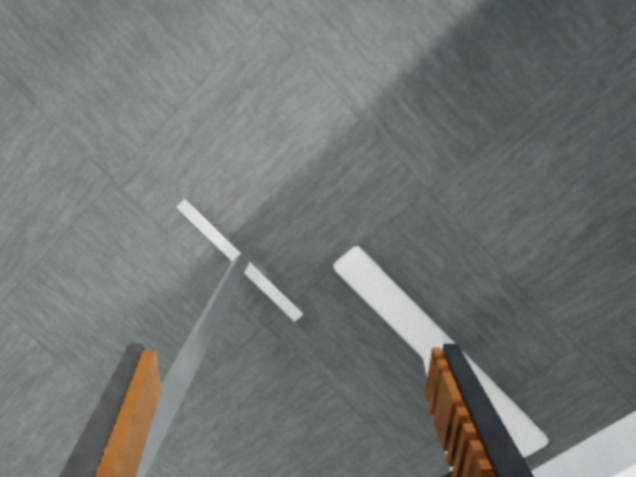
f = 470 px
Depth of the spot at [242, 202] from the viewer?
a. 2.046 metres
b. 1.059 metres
b
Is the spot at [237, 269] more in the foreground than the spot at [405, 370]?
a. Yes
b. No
a
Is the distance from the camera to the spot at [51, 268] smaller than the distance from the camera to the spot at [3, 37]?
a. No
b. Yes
a
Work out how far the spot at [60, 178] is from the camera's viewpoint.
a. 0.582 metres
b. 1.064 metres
b
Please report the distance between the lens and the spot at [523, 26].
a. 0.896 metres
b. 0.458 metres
a
